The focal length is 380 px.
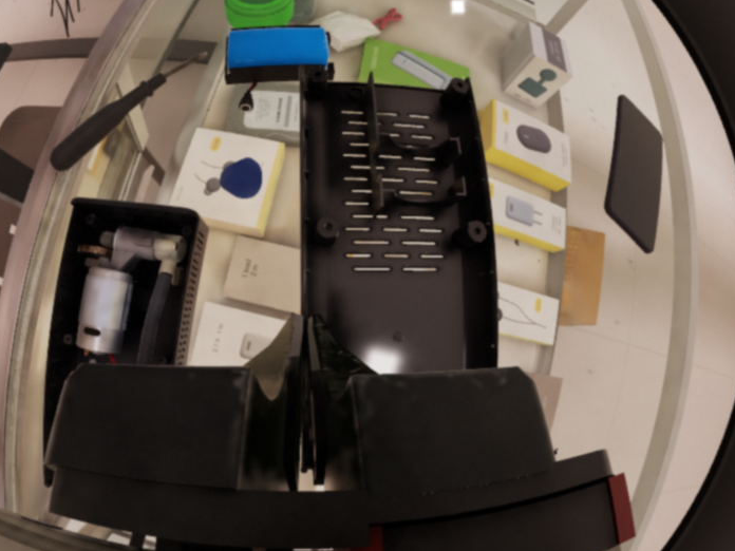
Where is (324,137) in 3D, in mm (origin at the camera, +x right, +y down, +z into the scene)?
(-18, -65, 167)

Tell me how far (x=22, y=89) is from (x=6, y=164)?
1.177 meters

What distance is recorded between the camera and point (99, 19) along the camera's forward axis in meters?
0.917

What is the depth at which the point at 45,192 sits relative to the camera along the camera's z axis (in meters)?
0.191

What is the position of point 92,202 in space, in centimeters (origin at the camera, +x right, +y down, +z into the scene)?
(-14.7, -4.3, 16.2)

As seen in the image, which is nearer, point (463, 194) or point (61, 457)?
point (61, 457)

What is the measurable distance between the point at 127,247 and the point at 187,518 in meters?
0.196

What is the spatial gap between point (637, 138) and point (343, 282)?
0.358 metres

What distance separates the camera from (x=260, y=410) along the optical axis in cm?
4.0

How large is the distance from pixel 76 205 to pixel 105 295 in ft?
0.199

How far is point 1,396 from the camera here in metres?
0.164

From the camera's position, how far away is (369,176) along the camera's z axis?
0.554 feet

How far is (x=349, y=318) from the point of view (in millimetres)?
160

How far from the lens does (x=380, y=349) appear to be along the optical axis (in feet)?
0.528

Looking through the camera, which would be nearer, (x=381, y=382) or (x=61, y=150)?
(x=381, y=382)

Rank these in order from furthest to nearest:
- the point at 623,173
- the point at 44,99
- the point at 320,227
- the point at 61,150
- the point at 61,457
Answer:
the point at 44,99, the point at 623,173, the point at 61,150, the point at 320,227, the point at 61,457

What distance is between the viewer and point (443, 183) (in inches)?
6.87

